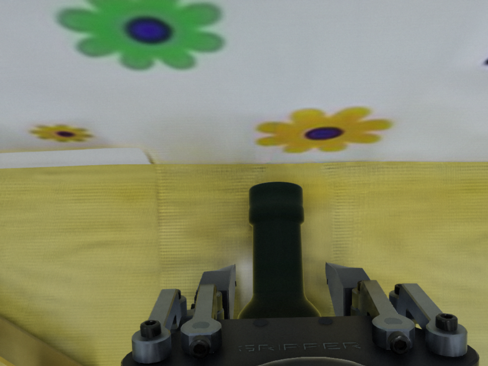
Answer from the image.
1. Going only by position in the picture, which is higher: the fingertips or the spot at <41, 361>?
The fingertips.
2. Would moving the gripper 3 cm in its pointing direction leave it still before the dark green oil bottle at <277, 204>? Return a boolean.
False
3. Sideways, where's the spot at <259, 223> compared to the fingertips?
Left 1.0 cm.
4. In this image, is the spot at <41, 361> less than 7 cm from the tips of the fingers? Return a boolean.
False
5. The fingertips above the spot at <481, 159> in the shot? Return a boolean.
False.
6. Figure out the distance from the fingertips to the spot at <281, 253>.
1.0 cm.
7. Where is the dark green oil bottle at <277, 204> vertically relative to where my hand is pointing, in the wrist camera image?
Up 3.2 cm.
